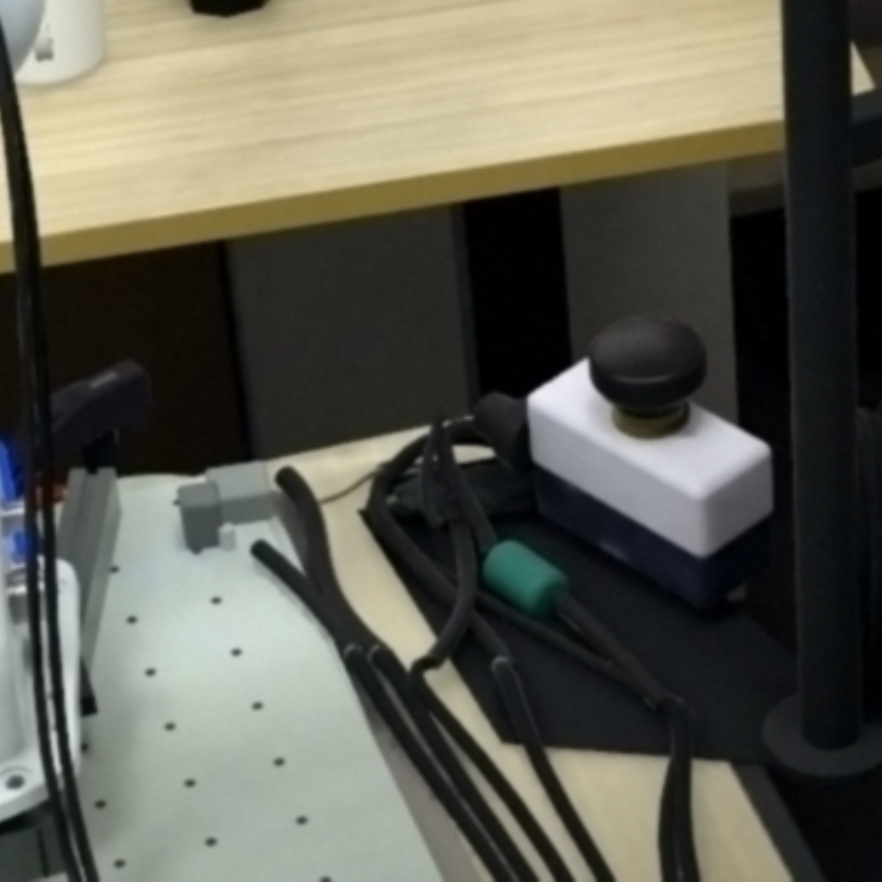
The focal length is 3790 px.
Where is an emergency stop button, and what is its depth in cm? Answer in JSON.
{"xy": [634, 473], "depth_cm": 172.9}
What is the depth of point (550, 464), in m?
1.781
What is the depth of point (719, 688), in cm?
171.4
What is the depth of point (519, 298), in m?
2.334
